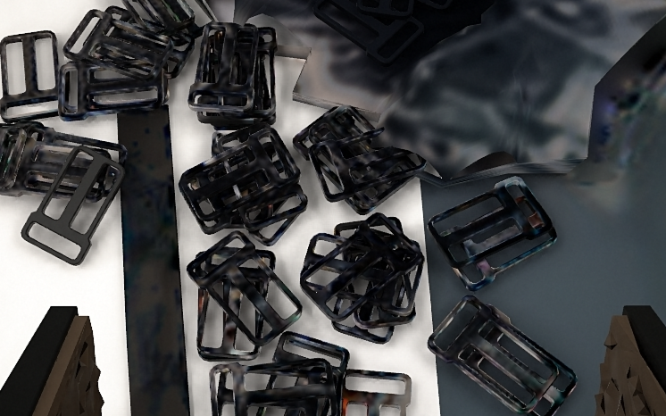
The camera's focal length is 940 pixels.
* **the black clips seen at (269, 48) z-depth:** 32.2 centimeters
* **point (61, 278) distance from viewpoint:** 29.1 centimeters
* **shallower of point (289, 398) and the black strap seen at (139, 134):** Point (289, 398)
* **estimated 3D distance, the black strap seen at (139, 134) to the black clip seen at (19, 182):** 4.2 centimeters
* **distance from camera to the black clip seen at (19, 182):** 29.7 centimeters
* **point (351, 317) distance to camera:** 28.8 centimeters
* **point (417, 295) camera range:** 29.2 centimeters
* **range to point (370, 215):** 29.3 centimeters
